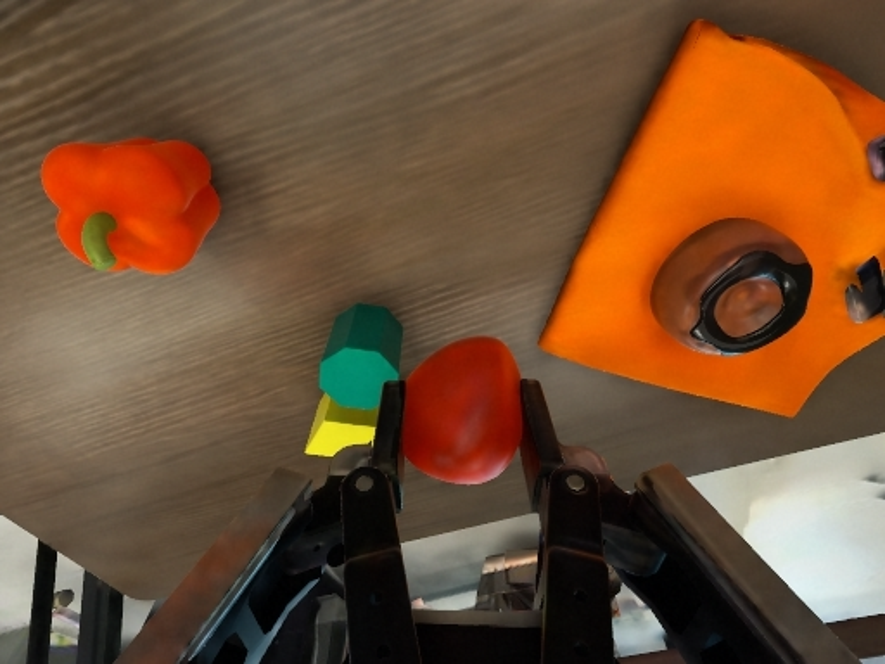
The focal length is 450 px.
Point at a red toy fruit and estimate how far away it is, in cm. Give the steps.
Location: (467, 372)
Edge pixels: (462, 338), (462, 483)
Apparent size = 483 − 338 = 145 px
Real size ≈ 4.4 cm
Distance from the camera = focal length × real size / apparent size = 450 × 4.4 / 145 = 13.7 cm
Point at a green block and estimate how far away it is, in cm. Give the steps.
Location: (356, 374)
Edge pixels: (354, 407), (367, 304)
Apparent size = √((367 − 354)² + (407 − 304)²) = 104 px
Real size ≈ 5.3 cm
Distance from the camera = focal length × real size / apparent size = 450 × 5.3 / 104 = 22.9 cm
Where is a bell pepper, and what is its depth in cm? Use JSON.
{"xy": [142, 178], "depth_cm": 14.6}
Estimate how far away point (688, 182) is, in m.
0.187
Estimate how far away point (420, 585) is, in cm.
176.6
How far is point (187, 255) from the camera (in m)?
0.165
